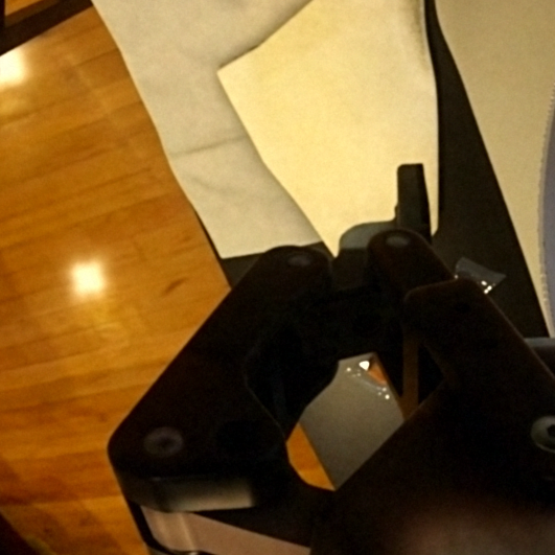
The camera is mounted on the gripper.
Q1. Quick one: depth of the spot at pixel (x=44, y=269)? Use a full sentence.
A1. The camera sees the spot at pixel (x=44, y=269) at a depth of 1.501 m.

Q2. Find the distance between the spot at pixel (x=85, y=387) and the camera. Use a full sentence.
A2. The spot at pixel (x=85, y=387) is at a depth of 1.687 m.

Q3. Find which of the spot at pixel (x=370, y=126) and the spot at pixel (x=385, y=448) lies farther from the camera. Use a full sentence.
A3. Of the pair the spot at pixel (x=370, y=126) and the spot at pixel (x=385, y=448), the one farther out is the spot at pixel (x=370, y=126).

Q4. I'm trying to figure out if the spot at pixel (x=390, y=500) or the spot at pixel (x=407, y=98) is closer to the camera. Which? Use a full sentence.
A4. Of the spot at pixel (x=390, y=500) and the spot at pixel (x=407, y=98), the lower depth value goes to the spot at pixel (x=390, y=500).

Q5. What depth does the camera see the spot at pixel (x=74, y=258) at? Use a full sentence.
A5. In camera coordinates, the spot at pixel (x=74, y=258) has a depth of 1.475 m.

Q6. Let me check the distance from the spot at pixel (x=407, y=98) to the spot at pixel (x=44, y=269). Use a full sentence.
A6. In the real scene, the spot at pixel (x=407, y=98) and the spot at pixel (x=44, y=269) are separated by 1.248 m, point to point.

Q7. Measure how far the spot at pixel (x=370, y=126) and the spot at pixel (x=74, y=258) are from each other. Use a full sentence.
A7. Taking depth into account, the spot at pixel (x=370, y=126) and the spot at pixel (x=74, y=258) are 1.166 m apart.

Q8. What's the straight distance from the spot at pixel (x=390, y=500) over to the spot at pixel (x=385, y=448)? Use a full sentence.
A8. A straight line from the spot at pixel (x=390, y=500) to the spot at pixel (x=385, y=448) would be 0.010 m long.

